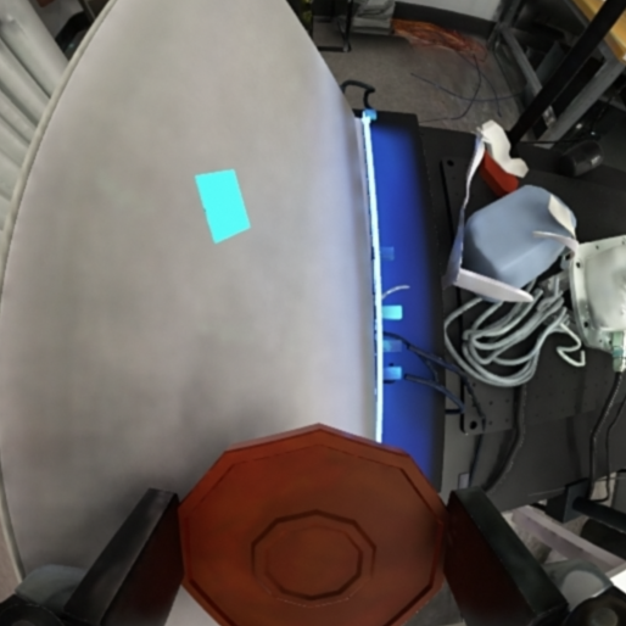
**Question:** Find the distance between the black rounded cylinder seen at [588, 154] and the camera.
**Answer:** 15.6 in

**Question:** How far do you reckon the black rounded cylinder seen at [588, 154] is from the coiled grey cable seen at [521, 307]?
**Answer:** 13.1 in

**Question:** Need depth of the orange disc seen at [337, 513] from the camera.
**Answer:** 2.4 in

**Question:** What depth would a depth sensor at the camera report for the black cable seen at [598, 426]?
**Answer:** 12.7 in

**Question:** At what distance from the camera does point [300, 357] appear?
**Answer:** 5.7 in

**Question:** What depth does the camera see the blue-grey block seen at [536, 236] at?
**Answer:** 11.6 in

